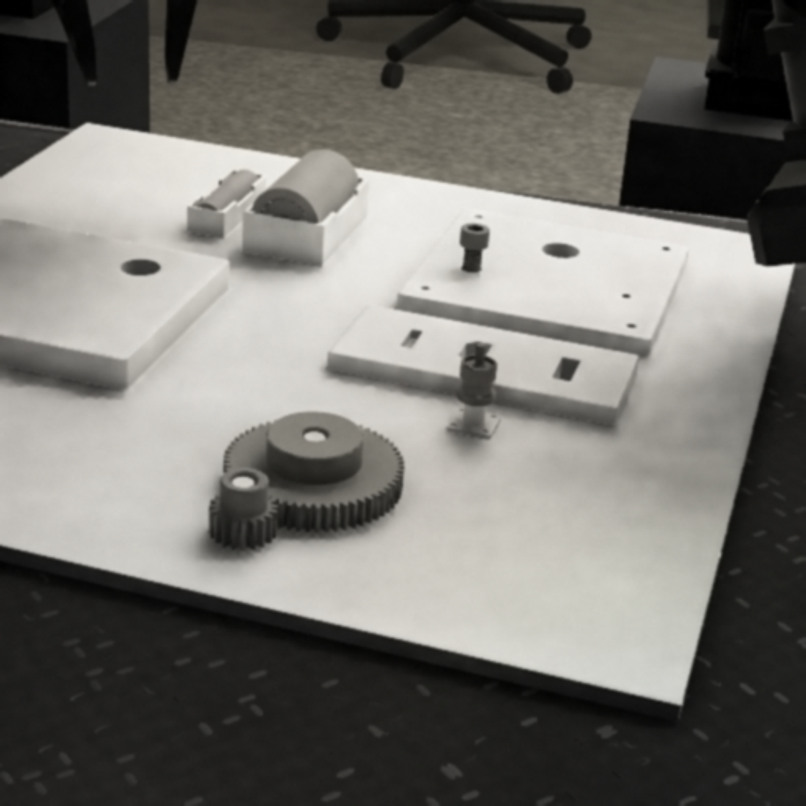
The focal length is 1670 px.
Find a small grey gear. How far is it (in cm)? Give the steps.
Position in the image: (255, 523)
Endpoints: (241, 550), (246, 467)
Size in the image = sqrt((246 - 241)^2 + (550 - 467)^2) = 83 px
True size ≈ 2.7 cm
Depth = focal length * true size / size in the image = 1670 * 2.7 / 83 = 54.3 cm
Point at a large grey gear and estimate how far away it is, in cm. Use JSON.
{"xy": [373, 485], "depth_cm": 56.8}
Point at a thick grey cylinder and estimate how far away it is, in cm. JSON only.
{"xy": [303, 192], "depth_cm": 74.5}
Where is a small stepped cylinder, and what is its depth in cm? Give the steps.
Position in the image: (474, 384)
Endpoints: (475, 406), (478, 343)
Size in the image = sqrt((478 - 475)^2 + (406 - 343)^2) = 63 px
True size ≈ 2.4 cm
Depth = focal length * true size / size in the image = 1670 * 2.4 / 63 = 63.6 cm
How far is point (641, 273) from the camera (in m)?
0.749
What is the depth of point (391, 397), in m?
0.646
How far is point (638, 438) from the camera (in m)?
0.630
